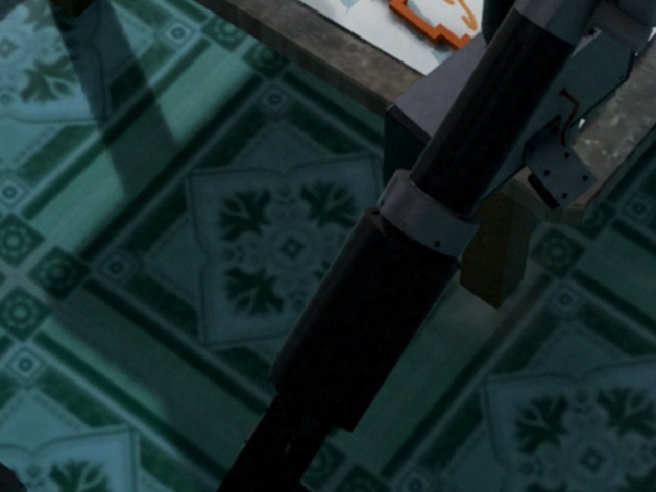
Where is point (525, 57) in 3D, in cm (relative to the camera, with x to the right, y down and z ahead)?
(8.9, -8.5, 83.5)

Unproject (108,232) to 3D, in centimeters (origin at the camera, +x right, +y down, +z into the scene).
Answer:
(-18.2, -1.1, 154.4)

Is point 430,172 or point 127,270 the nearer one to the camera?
point 430,172

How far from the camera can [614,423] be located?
146.7 centimetres

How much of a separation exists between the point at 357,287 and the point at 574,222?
1.256ft

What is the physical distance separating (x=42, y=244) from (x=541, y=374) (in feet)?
1.392

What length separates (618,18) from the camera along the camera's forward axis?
2.717 feet

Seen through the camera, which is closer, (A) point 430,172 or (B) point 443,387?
(A) point 430,172

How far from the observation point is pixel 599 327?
1505mm

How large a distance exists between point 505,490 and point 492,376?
0.314 ft

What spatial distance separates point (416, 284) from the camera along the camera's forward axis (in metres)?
0.860

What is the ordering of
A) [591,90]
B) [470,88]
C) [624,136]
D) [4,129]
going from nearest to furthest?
[470,88] < [591,90] < [624,136] < [4,129]

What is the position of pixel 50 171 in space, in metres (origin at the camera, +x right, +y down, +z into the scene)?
(-0.235, -0.063, 1.571)

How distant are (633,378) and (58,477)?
0.461 meters

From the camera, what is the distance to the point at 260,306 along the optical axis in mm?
1513

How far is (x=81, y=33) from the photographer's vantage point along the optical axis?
5.364 ft

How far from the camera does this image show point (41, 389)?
1.479 m

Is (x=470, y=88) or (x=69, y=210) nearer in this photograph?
(x=470, y=88)

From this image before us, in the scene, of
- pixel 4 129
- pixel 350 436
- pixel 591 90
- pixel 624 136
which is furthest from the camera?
pixel 4 129

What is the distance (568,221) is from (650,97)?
0.341 ft

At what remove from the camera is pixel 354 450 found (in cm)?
145.6

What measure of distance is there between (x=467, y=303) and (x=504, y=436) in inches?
4.65

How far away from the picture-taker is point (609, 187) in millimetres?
1218
